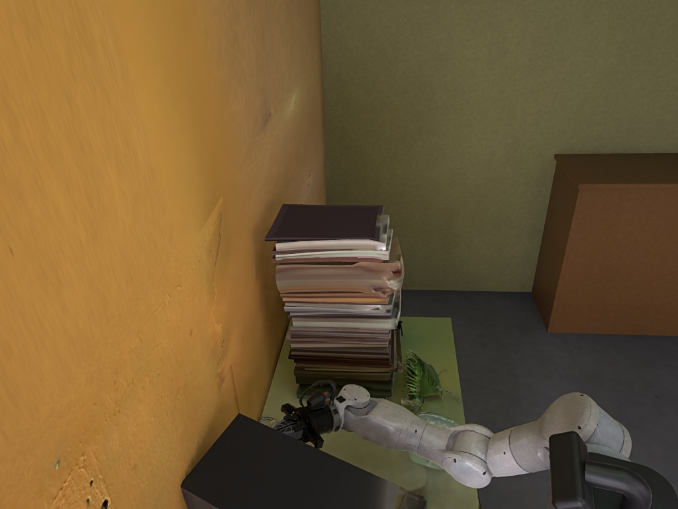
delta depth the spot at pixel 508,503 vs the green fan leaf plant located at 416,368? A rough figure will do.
Around 0.5m
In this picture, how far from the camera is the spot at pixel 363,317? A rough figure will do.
Around 1.4m
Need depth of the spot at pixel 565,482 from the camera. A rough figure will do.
Around 0.7m
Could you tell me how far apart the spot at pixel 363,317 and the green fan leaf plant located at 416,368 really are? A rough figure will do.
Around 0.3m
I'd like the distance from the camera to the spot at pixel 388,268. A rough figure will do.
Around 1.3m
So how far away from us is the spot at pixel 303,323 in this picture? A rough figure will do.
Around 1.4m
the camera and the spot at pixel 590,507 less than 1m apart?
Yes
